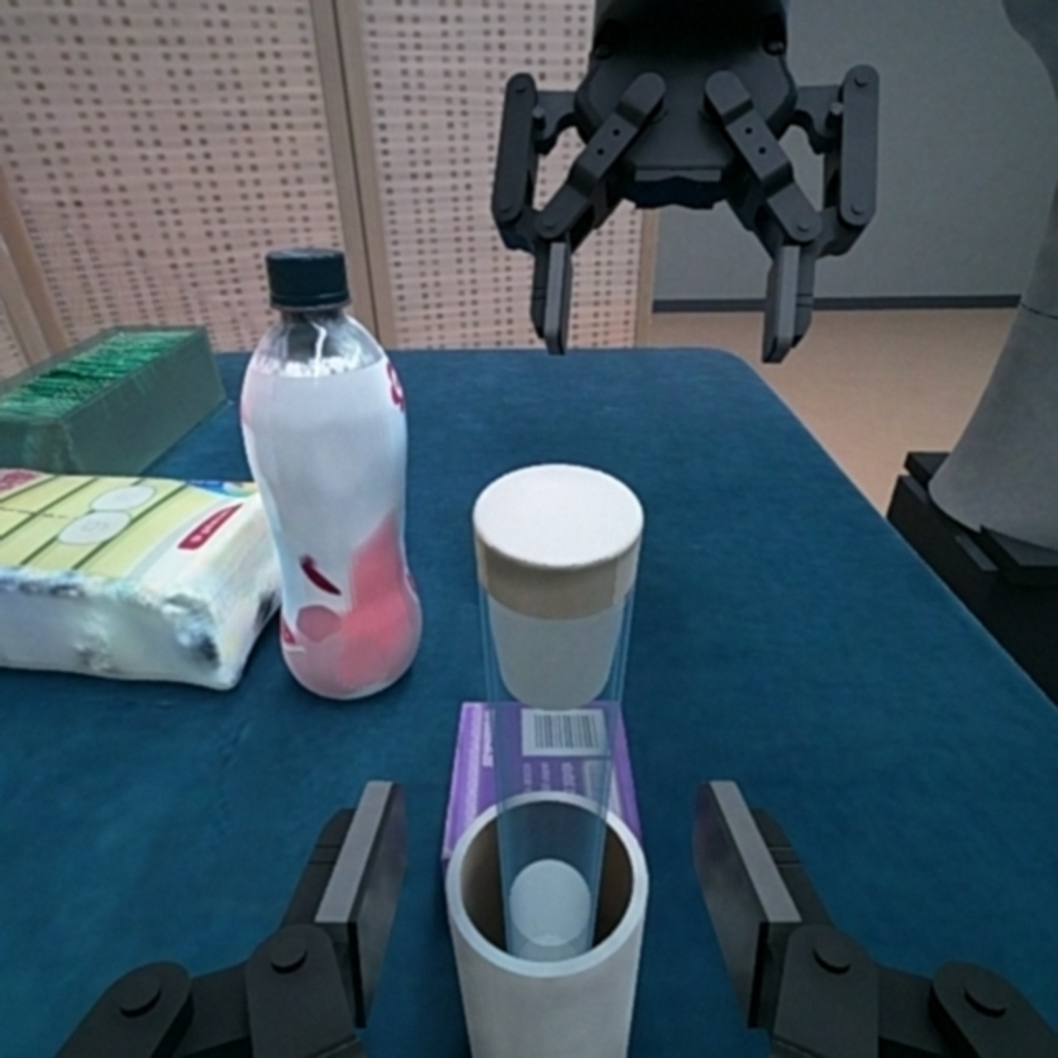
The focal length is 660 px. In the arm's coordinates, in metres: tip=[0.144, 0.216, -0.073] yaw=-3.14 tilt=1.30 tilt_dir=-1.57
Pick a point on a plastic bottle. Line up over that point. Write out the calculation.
Plastic bottle: pixel (321, 428)
Where the gripper would land: (550, 881)
Gap right in the image ≈ -0.085 m
Gap up in the image ≈ 0.153 m
Image right, in the arm's axes = (cos(yaw), sin(yaw)) = (cos(-3.14), sin(-3.14)) = (-1.000, -0.002)
Image up, in the arm's axes = (-sin(yaw), cos(yaw)) = (0.002, -1.000)
Move = gap right * image right + gap up * image up = -0.085 * (-1.000, -0.002) + 0.153 * (0.002, -1.000) = (0.085, -0.153) m
Goal = tip + move = (0.144, 0.216) + (0.085, -0.153) = (0.229, 0.063) m
Distance to move = sqrt(0.085^2 + (-0.153)^2) = 0.175 m
Lined up before moving (within 0.02 m)? 0.175 >= 0.02, so no
